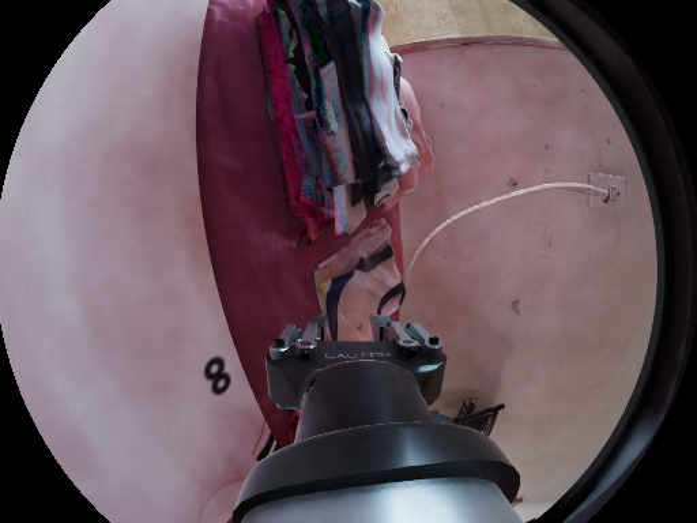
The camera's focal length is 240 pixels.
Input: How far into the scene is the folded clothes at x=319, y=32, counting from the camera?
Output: 4.7 in
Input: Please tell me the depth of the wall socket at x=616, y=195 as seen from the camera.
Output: 11.3 in
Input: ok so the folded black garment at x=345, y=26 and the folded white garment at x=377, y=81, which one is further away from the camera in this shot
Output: the folded white garment
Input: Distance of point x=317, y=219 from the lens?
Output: 8.4 in
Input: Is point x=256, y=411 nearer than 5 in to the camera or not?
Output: nope
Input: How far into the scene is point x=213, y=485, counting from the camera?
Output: 4.2 in
